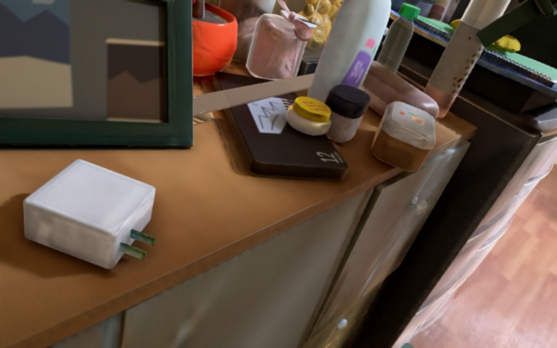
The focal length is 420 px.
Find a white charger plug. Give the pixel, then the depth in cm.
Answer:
(70, 225), 23.2 cm

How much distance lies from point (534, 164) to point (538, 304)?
1.24m

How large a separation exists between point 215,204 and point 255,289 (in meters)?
0.10

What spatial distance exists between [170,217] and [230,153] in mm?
111

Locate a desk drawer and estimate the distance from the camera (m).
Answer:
(378, 223), 0.522 m

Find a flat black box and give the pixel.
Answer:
(308, 153)

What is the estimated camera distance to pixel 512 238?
6.820 feet

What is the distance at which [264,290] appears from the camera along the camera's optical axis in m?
0.39

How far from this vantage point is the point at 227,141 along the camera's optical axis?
1.329ft

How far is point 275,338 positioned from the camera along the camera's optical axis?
1.600ft

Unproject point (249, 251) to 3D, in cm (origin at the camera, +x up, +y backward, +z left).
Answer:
(-5.9, -32.3, 2.3)

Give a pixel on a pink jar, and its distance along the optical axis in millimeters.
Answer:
[268, 54], 534 millimeters

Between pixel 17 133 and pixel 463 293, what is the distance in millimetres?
1663

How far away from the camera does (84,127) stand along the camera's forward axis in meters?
0.33

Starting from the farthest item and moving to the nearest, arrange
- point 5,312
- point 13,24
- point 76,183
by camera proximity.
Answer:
point 13,24 → point 76,183 → point 5,312

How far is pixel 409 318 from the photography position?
2.759ft

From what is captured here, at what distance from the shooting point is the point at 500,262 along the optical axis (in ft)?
6.12

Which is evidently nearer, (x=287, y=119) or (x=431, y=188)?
(x=287, y=119)

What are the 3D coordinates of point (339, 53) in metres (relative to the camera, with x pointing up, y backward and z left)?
(0.145, -0.504, -0.072)

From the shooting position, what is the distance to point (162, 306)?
0.902ft

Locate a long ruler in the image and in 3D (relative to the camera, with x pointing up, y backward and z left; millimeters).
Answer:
(254, 94), at (90, -476, 27)

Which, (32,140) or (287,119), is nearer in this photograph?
(32,140)
